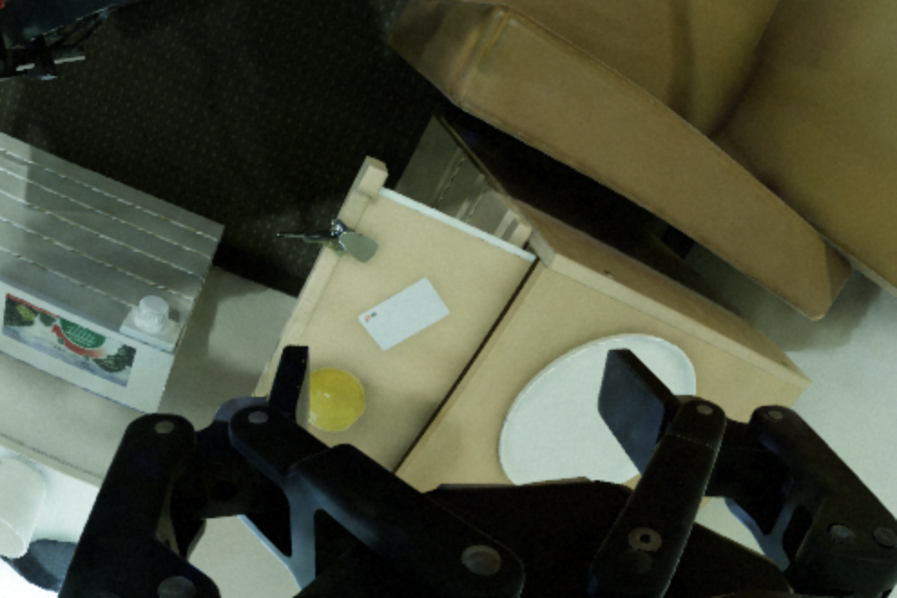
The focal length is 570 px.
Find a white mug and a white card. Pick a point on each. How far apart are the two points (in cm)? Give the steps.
White mug: pixel (4, 486), depth ≈ 51.2 cm
White card: pixel (395, 316), depth ≈ 60.7 cm
Gap in the image plane ≈ 48.6 cm
Depth gap = 60.7 - 51.2 = 9.5 cm
Distance = sqrt(gap in the image plane^2 + depth gap^2) = sqrt(48.6^2 + 9.5^2) = 49.5 cm
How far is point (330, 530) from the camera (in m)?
0.09
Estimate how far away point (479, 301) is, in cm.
61.0
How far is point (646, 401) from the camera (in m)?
0.13
